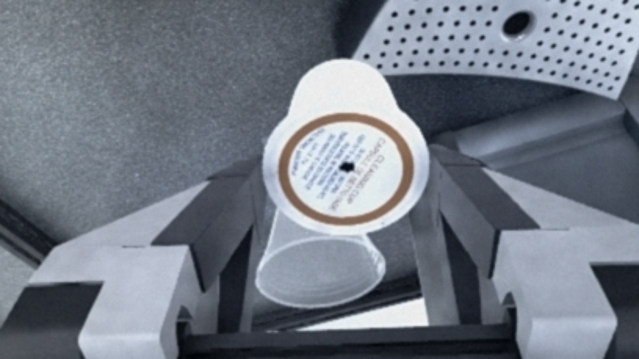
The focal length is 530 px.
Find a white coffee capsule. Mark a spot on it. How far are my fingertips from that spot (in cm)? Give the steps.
Where the fingertips would meet: at (344, 157), depth ≈ 16.9 cm
White coffee capsule: at (354, 168), depth ≈ 16.6 cm
Ahead = object depth − fingertip depth = 16.6 − 16.9 = -0.3 cm
Right of the fingertips ≈ 0.3 cm
Down from the fingertips ≈ 0.4 cm
Total distance = √(ahead² + right² + down²) = √((-0.3)² + 0.3² + 0.4²) = 0.6 cm
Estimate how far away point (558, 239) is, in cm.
8.9
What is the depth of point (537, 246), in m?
0.09
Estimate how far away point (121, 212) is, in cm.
42.8
